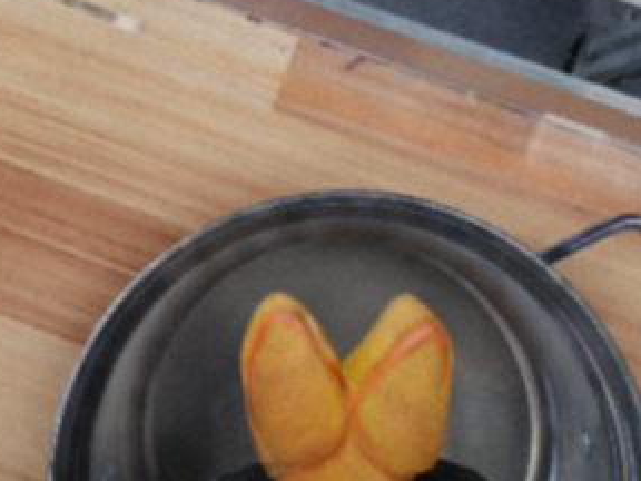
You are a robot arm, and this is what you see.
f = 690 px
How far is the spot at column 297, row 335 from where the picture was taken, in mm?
111 mm
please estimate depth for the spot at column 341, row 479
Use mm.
106 mm
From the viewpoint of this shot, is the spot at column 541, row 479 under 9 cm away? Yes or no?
No
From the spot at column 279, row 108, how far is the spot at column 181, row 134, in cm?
2.2 cm
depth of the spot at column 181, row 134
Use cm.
14.7 cm
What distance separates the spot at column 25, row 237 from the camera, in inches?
5.8 in
